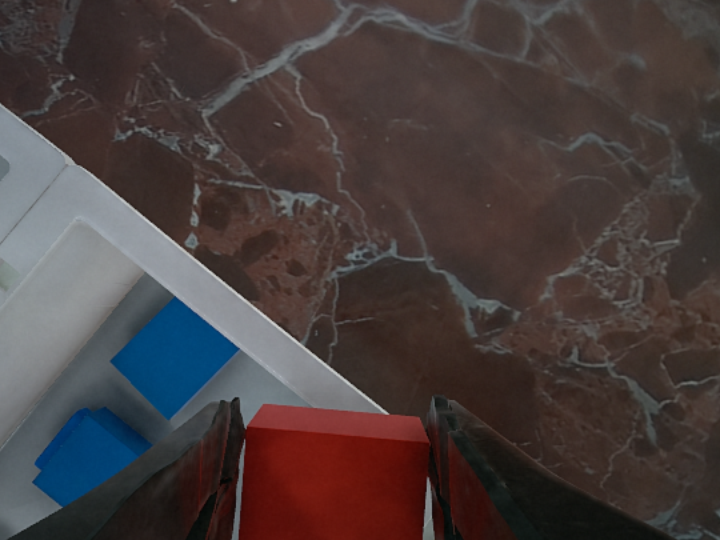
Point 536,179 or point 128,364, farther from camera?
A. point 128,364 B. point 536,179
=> B.
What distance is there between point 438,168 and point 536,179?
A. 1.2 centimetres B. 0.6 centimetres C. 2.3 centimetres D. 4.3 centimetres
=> D.
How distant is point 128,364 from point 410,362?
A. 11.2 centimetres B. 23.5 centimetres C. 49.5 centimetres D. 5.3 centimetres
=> A.
